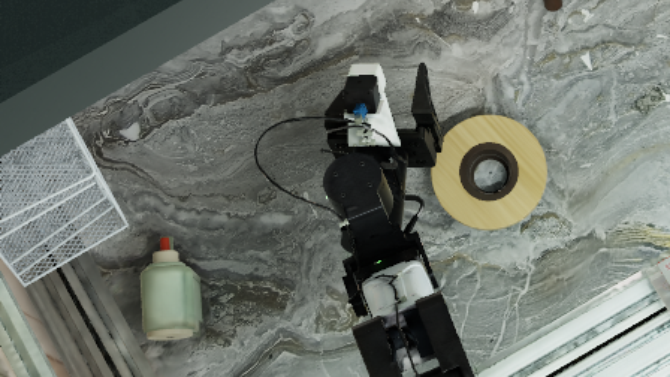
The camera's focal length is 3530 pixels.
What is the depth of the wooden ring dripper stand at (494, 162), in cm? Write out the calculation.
Physical size ≈ 12.0 cm
Opposite edges: (468, 226), (512, 120)
Apparent size = √((512 - 468)² + (226 - 120)²) = 115 px
Depth = focal length · physical size / apparent size = 3530 · 12.0 / 115 = 368.3 cm
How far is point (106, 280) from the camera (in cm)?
368.3
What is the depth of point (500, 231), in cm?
368.1
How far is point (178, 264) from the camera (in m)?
3.610
